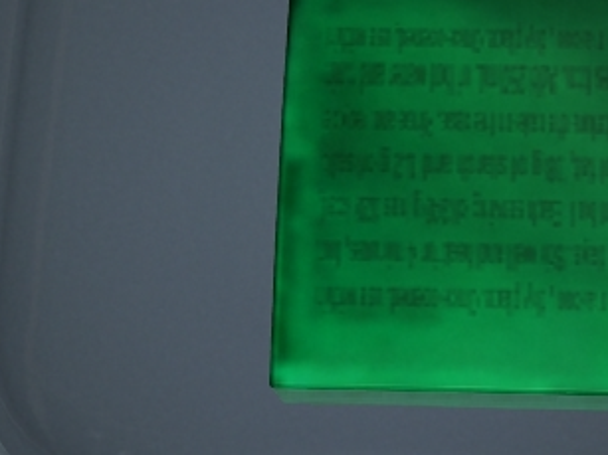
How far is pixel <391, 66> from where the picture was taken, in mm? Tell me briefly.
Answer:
Its depth is about 138 mm.
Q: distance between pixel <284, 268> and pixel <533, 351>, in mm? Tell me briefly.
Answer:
My estimate is 29 mm.
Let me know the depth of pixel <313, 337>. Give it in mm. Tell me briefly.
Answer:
The depth is 132 mm.
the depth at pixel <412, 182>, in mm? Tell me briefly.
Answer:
Pixel <412, 182> sits about 135 mm away.
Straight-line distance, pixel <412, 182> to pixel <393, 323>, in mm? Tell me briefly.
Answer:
Looks like 16 mm.
